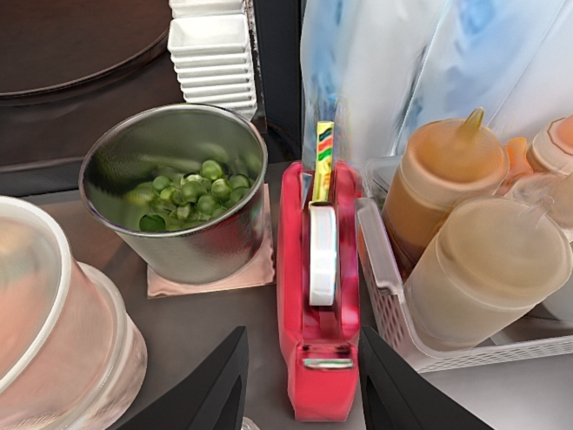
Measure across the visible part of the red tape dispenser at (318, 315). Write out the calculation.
Physical size ≈ 17.2 cm
Opposite edges: (318, 201), (318, 421)
Apparent size = 421 − 201 = 220 px
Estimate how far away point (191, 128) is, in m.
0.349
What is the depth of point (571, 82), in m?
0.243
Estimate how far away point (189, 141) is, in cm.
36.1
